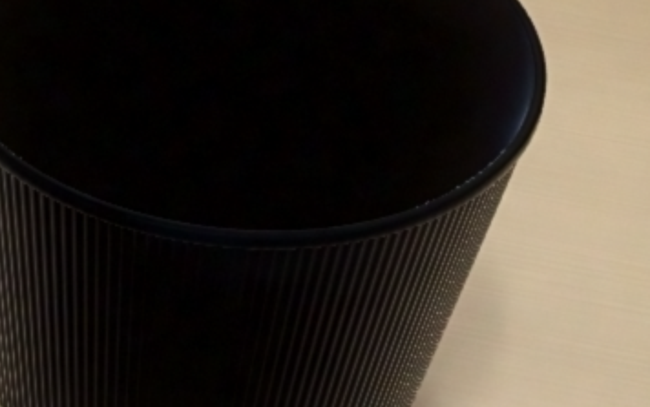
Prompt: What's the distance between point (314, 198) and point (139, 104)? (in cm)
Response: 4.4

Prompt: What is the distance between the black container at (157, 305) and point (53, 267), measured point to point? (in cm)
Response: 2.3

Prompt: Tell me the distance from the viewpoint to point (561, 161). (in cm)
Response: 108.6

Prompt: Quick one: depth of the black container at (157, 305)? (in cm)
Response: 93.1

Prompt: please estimate depth for point (139, 104)
(in cm)
Response: 103.5

Prompt: In this picture, how far from the camera is point (287, 241)? (in cm)
Response: 91.4

Prompt: What is the distance between the camera and point (161, 57)? (in cm)
Response: 103.1

Prompt: I need to know if point (583, 39) is closer than 60 cm to the camera. Yes or no?
Response: no

